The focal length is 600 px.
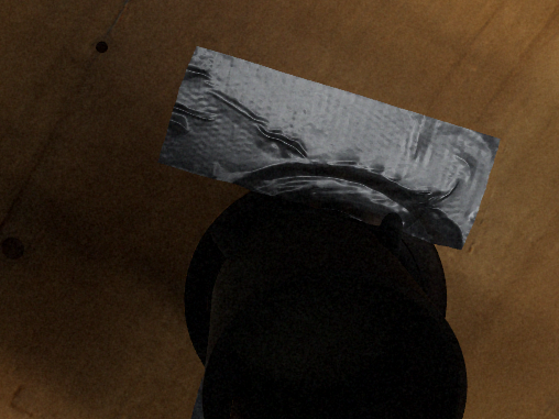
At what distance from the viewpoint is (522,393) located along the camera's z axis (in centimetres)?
26.8

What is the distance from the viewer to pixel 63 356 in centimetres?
25.7

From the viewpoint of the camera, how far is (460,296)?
0.836ft

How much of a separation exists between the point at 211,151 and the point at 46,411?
133 millimetres

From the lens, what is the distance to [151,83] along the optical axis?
0.743ft

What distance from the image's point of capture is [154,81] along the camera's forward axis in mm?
226

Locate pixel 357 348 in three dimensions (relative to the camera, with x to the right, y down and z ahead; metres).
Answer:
(0.031, 0.055, 0.256)

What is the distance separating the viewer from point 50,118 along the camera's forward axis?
0.229m

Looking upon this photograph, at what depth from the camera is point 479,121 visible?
0.235m

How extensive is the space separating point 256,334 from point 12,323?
10.1 centimetres

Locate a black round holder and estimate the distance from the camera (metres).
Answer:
(317, 308), 0.251 metres

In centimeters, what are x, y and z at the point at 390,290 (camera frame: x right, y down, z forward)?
(4.4, 3.1, 25.0)

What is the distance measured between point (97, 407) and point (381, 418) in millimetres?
119

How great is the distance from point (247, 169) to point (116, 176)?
5.2cm

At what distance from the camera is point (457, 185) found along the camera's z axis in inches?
9.49
